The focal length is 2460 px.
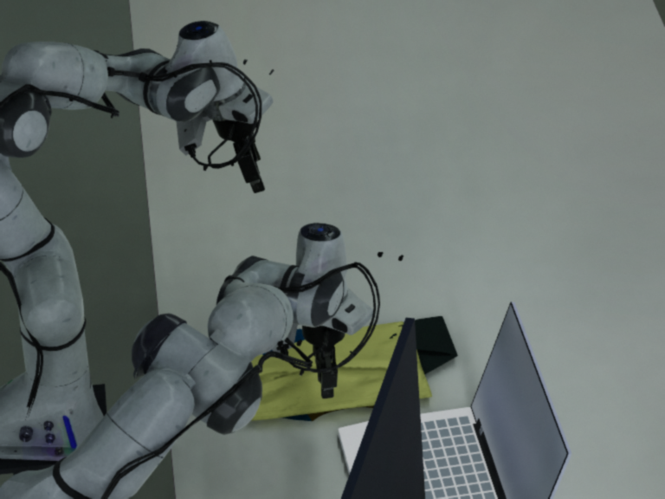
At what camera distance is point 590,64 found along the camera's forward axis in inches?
206.94

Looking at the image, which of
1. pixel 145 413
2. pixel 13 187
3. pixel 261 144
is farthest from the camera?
pixel 261 144

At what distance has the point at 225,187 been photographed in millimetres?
4948

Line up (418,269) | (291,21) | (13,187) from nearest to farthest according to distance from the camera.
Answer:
(13,187) → (418,269) → (291,21)

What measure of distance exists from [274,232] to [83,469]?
1250mm

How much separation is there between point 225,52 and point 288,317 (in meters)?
0.611

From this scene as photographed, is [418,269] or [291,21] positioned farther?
[291,21]

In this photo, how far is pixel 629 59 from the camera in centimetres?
526.8

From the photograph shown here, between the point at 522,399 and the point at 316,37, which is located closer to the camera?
the point at 522,399

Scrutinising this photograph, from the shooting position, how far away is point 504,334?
14.028ft

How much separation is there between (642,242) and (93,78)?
125.2 centimetres

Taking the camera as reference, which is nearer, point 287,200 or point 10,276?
point 10,276

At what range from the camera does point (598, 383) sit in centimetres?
446.0

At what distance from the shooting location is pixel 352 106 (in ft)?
16.923

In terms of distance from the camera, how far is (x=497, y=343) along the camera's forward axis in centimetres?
430.3

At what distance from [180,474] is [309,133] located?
1030mm

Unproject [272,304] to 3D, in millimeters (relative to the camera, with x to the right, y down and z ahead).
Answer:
(-94, 86, 3830)

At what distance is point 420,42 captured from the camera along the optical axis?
17.510 ft

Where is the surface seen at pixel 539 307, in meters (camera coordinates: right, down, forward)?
(0.391, 0.110, 4.630)

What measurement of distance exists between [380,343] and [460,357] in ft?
0.491

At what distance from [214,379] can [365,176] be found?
1310 millimetres

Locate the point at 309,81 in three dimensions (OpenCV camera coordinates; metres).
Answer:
(-0.049, -0.359, 5.234)

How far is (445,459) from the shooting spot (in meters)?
4.292
